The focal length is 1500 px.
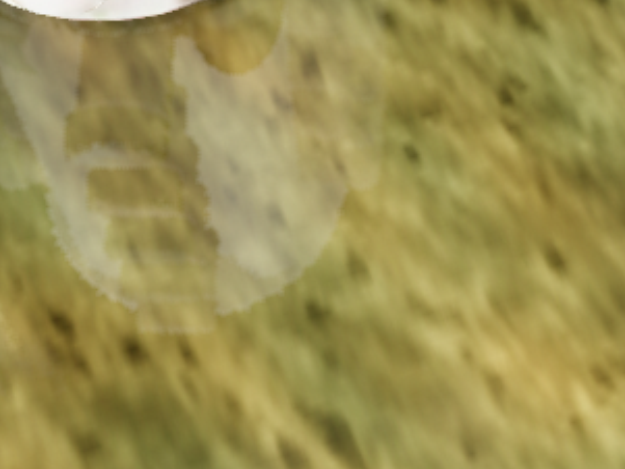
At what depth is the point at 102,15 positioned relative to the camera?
0.582 m

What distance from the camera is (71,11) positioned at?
528 mm

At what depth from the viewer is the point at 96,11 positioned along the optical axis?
0.581 meters

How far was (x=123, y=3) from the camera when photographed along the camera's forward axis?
579 millimetres
